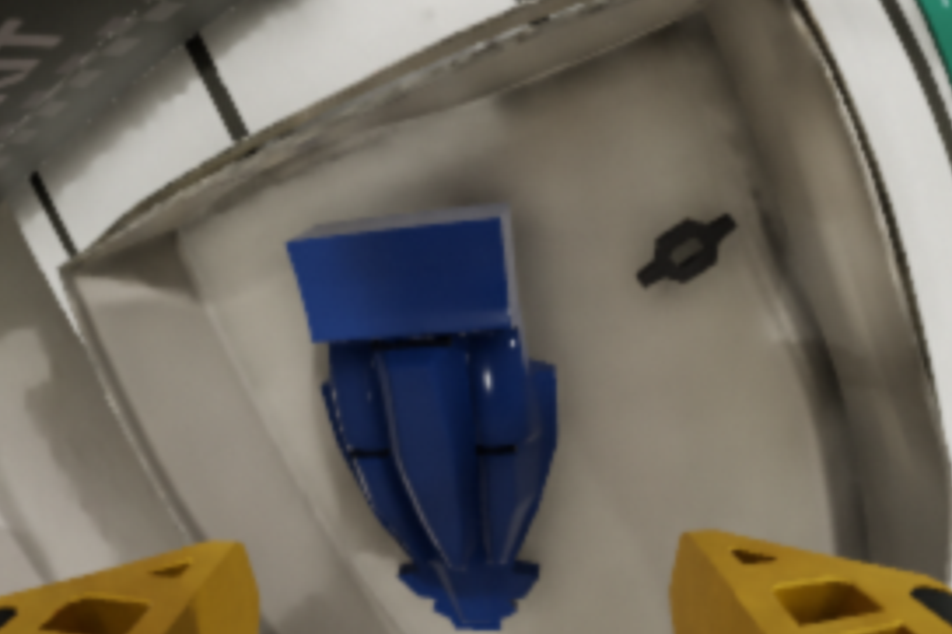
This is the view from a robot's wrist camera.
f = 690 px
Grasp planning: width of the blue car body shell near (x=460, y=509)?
I'd estimate 5.5 cm.
